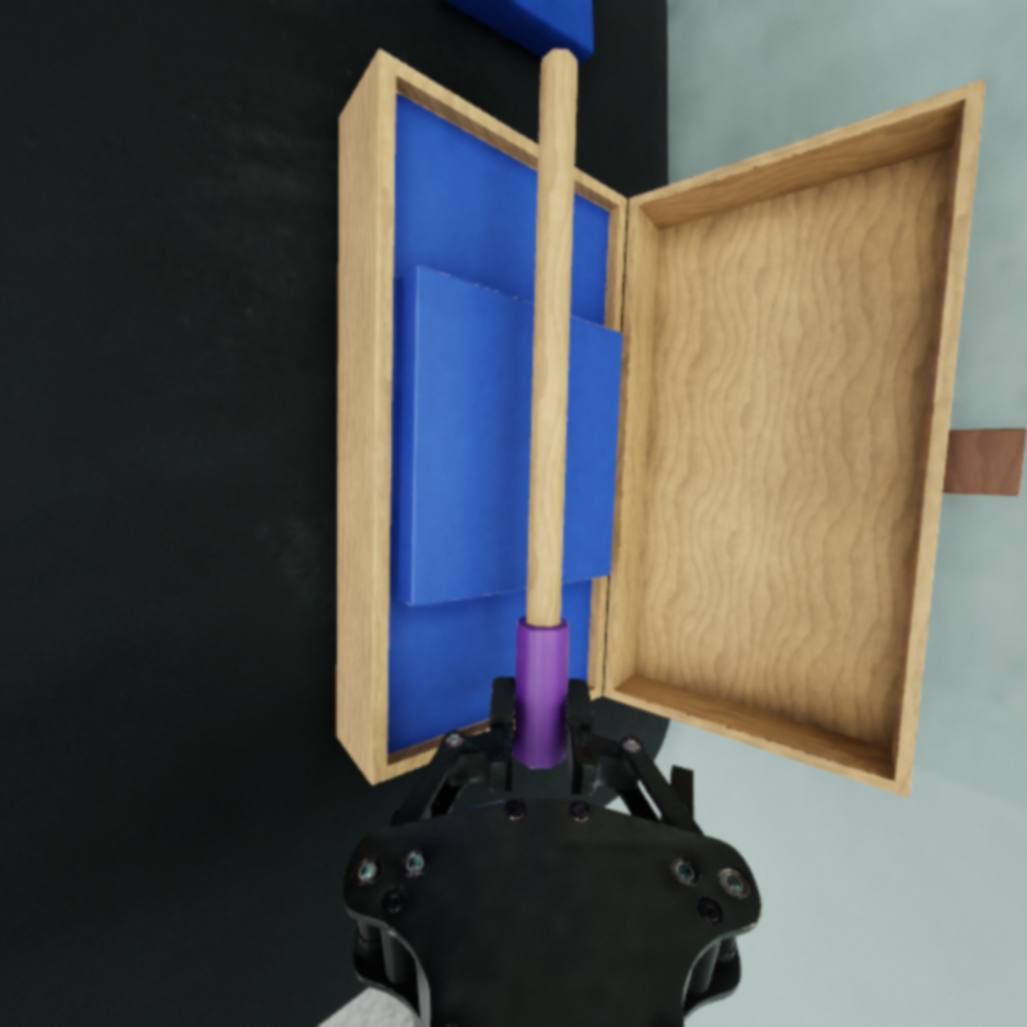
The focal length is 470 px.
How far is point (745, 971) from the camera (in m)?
0.38
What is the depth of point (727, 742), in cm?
36.4
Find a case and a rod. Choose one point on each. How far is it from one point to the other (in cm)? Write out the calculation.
Case: pixel (788, 591), depth: about 22.7 cm
Rod: pixel (549, 442), depth: about 15.4 cm
Difference across the image: about 13.3 cm
Depth difference = 22.7 - 15.4 = 7.3 cm
Distance = sqrt(difference across the image^2 + depth difference^2) = sqrt(13.3^2 + 7.3^2) = 15.2 cm
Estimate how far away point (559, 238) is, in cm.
15.0
